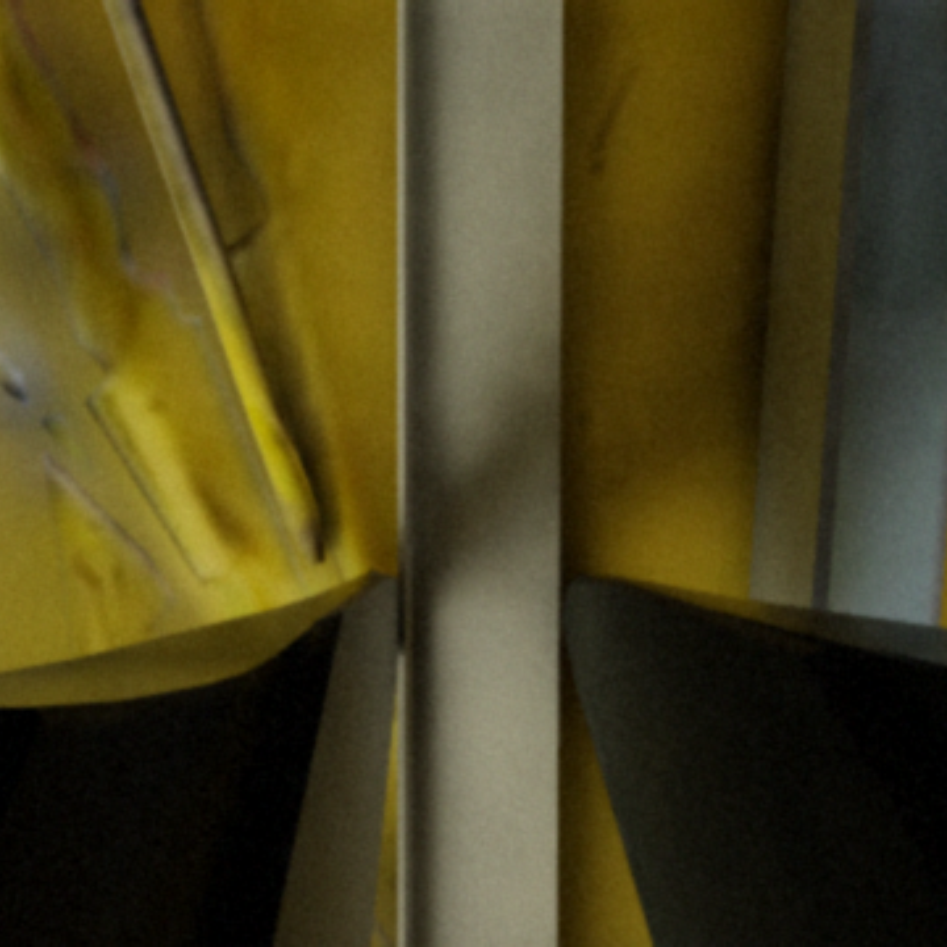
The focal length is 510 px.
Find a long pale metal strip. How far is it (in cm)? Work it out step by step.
Location: (459, 766)
Opposite edges: (397, 473), (559, 473)
Apparent size = 559 - 397 = 162 px
Physical size ~ 3.1 cm
Distance from the camera = focal length * physical size / apparent size = 510 * 3.1 / 162 = 9.8 cm
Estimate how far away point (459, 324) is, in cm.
9.7
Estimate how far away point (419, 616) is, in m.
0.100
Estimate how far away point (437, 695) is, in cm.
10.0
